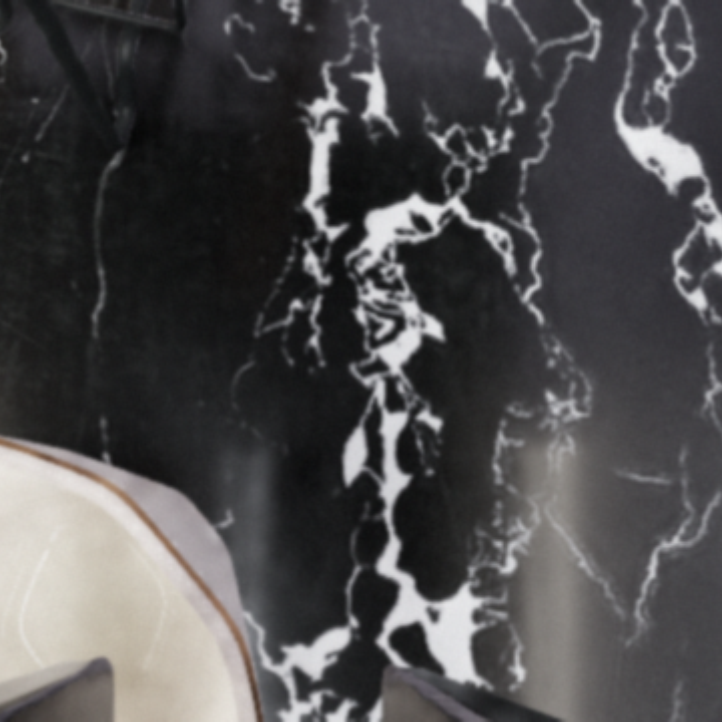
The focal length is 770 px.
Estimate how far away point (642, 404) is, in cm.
21.7
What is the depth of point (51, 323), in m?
0.22
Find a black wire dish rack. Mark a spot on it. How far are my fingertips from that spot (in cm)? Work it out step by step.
Where the fingertips would meet: pixel (246, 652), depth ≈ 9.2 cm
Black wire dish rack: pixel (133, 27), depth ≈ 20.1 cm
Ahead = object depth − fingertip depth = 20.1 − 9.2 = 10.9 cm
Right of the fingertips ≈ -3.3 cm
Down from the fingertips ≈ -12.3 cm
Straight-line distance = √(ahead² + right² + down²) = √(10.9² + (-3.3)² + (-12.3)²) = 16.8 cm
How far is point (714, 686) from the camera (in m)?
0.21
